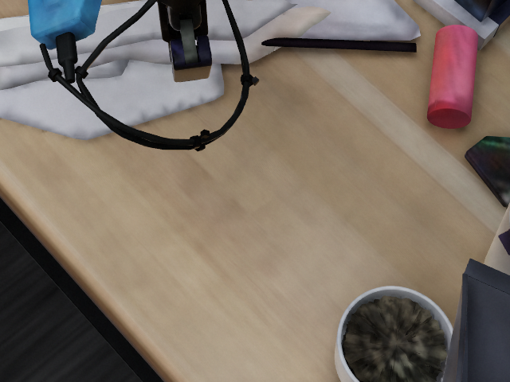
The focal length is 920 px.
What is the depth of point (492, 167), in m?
0.744
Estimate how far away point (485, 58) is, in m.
0.794
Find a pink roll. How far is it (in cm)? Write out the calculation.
Position in the image: (451, 111)
Opposite edges: (448, 128), (457, 24)
Apparent span = sqrt((457 - 448)**2 + (128 - 24)**2) = 104 px
Actual span ~ 8.7 cm
Depth = focal length * actual span / apparent span = 920 * 8.7 / 104 = 77.0 cm
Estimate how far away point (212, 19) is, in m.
0.797
